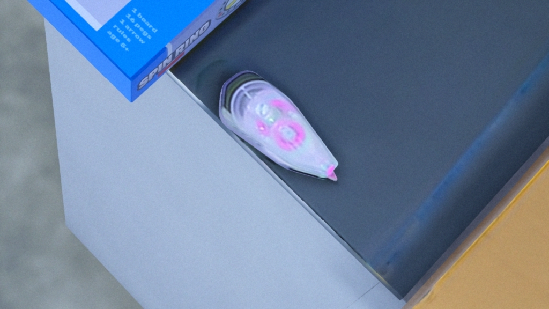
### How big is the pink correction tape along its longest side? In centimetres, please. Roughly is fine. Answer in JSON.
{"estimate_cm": 10}

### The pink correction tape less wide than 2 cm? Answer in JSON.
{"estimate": false}

